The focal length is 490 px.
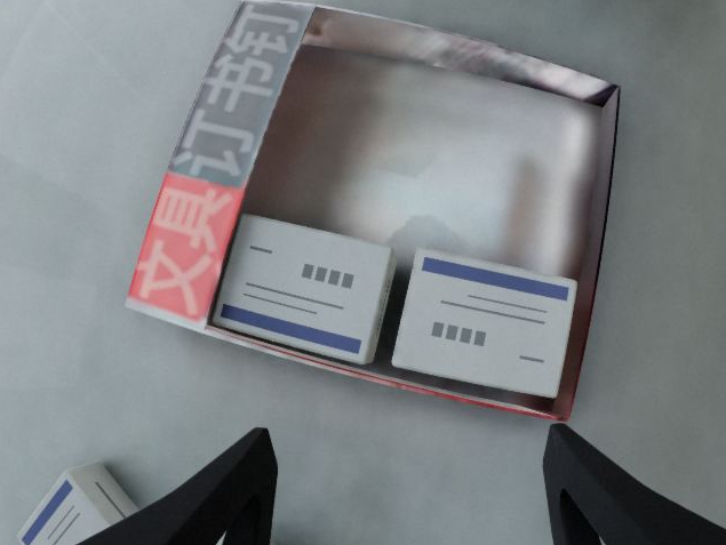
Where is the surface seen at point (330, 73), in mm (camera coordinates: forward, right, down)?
(198, -15, -84)

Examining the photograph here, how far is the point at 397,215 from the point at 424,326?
0.050 m

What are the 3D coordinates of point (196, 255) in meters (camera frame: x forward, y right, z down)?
(0.161, -0.056, -0.005)

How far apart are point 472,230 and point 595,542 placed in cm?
12.2

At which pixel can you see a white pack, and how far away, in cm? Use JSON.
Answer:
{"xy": [457, 320], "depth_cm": 15.1}

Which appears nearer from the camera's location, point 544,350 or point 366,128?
point 544,350

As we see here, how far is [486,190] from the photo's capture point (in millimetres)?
182

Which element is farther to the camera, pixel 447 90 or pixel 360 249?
pixel 447 90

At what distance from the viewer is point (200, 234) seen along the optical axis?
162 mm

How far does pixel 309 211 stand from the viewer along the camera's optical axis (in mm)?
189

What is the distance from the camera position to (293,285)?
0.159 metres

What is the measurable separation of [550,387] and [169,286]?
129mm

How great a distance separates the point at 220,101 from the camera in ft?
0.555

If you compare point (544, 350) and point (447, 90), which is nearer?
point (544, 350)

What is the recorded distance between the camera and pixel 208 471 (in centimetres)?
8.2

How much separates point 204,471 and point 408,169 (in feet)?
0.452

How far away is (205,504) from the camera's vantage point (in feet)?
0.233

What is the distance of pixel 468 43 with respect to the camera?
0.560 feet
